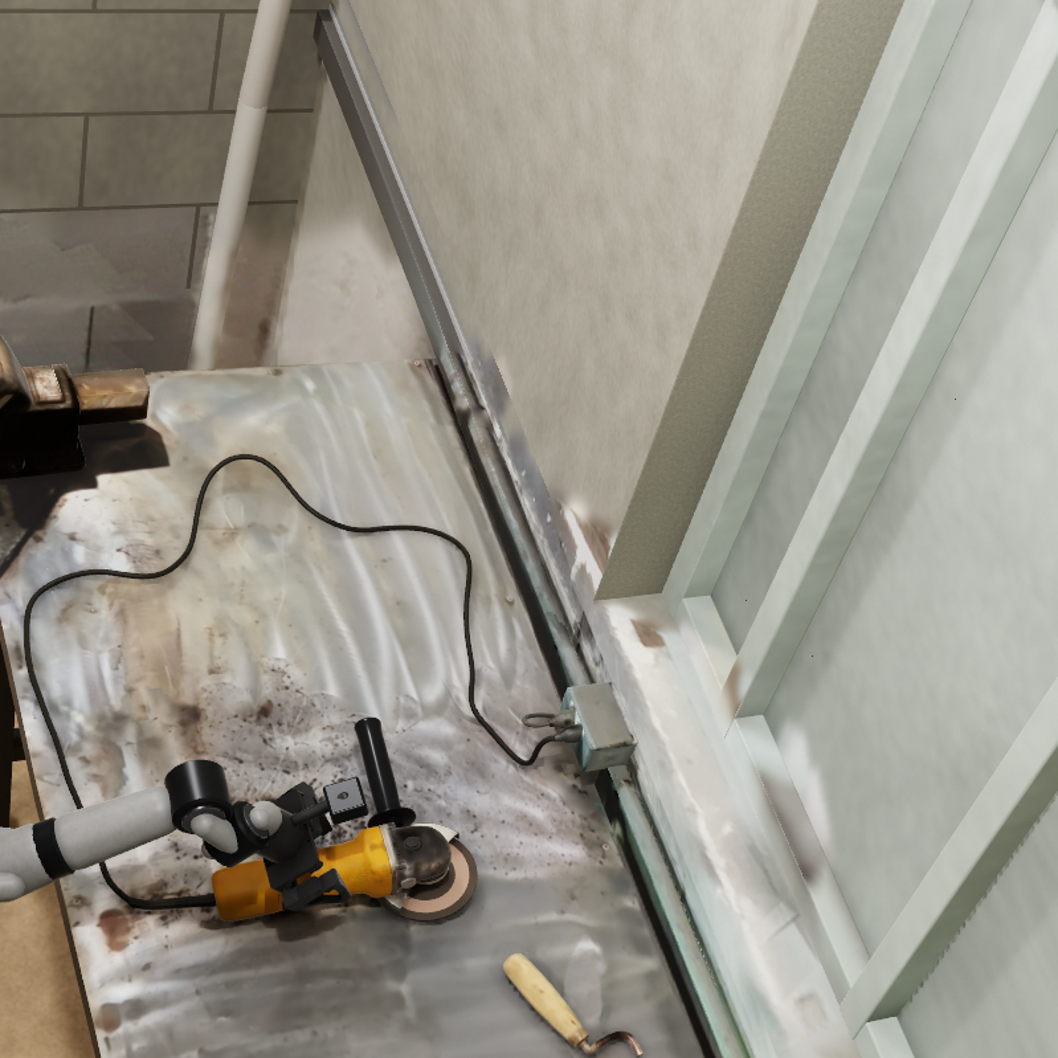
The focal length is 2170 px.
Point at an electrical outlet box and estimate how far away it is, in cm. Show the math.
Pixel: (599, 739)
Endpoints: (574, 685), (607, 767)
Size in pixels = √((607 − 574)² + (767 − 685)²) = 88 px
Real size ≈ 11.1 cm
Distance = focal length × real size / size in pixels = 2170 × 11.1 / 88 = 273.7 cm
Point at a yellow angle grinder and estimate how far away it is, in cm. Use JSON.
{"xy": [433, 861], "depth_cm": 253.1}
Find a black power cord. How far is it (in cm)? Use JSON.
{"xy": [429, 531], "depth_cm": 293.9}
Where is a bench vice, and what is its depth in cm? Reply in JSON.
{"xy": [49, 437], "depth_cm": 281.2}
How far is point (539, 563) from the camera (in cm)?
289.0
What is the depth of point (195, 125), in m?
3.587
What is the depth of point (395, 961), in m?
2.533
